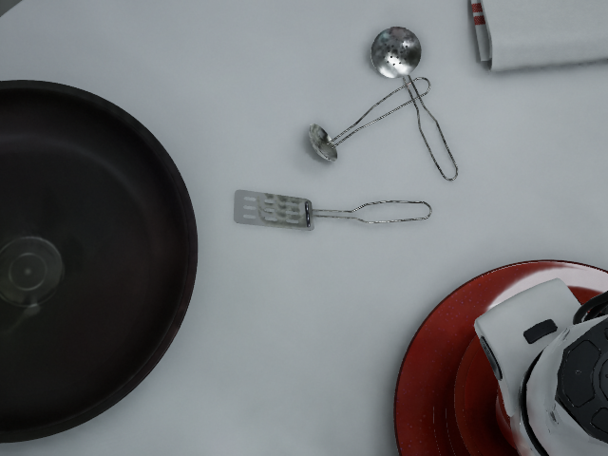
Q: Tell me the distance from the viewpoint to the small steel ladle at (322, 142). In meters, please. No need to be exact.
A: 1.3
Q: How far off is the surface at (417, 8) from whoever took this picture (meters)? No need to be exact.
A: 1.3
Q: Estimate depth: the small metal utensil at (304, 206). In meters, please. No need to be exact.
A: 1.2
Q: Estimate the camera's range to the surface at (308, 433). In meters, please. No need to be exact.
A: 1.2
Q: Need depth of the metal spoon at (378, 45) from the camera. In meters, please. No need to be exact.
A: 1.3
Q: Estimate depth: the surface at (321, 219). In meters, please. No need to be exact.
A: 1.2
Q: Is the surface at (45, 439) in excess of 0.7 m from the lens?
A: Yes
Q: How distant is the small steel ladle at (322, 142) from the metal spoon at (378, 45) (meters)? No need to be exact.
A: 0.1
